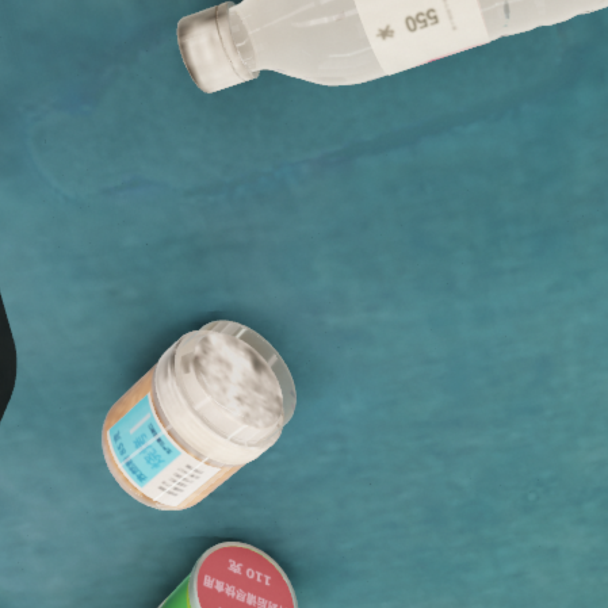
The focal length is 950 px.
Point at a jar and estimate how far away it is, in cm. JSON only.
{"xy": [156, 481], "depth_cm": 46.8}
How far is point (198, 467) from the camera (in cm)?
46.2
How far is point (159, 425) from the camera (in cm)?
45.8
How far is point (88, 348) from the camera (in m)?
0.513
